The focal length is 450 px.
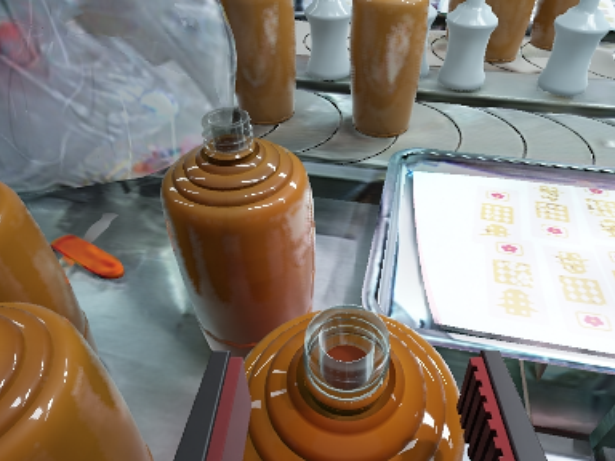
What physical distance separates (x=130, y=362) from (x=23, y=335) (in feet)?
0.643

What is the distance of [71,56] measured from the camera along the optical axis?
16.90 inches

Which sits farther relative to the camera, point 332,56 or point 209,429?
point 332,56

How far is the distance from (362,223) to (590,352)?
24.2 centimetres

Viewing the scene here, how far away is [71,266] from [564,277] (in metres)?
0.424

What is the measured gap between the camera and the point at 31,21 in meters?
0.445

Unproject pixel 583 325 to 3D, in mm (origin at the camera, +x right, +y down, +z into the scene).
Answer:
(185, 64, 292)

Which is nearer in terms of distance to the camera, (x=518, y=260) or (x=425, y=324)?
(x=425, y=324)

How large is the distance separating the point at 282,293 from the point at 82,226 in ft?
0.984

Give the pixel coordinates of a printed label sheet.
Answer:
(505,232)

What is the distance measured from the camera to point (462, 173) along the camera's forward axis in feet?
1.549

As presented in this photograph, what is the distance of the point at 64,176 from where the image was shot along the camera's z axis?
18.64 inches

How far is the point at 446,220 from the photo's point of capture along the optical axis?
1.297 feet

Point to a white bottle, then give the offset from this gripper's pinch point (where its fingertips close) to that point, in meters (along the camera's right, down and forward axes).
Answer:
(577,52), offset (0.351, -0.279, 0.470)

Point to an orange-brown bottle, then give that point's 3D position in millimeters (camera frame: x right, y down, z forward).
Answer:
(228,279), at (-43, 27, 255)

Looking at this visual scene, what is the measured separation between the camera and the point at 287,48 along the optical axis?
538 millimetres

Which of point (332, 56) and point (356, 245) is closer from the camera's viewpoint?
point (356, 245)

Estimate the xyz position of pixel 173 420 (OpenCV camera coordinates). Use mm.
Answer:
(-91, 130, 318)

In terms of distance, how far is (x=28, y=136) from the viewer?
0.464m

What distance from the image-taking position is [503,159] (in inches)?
18.19
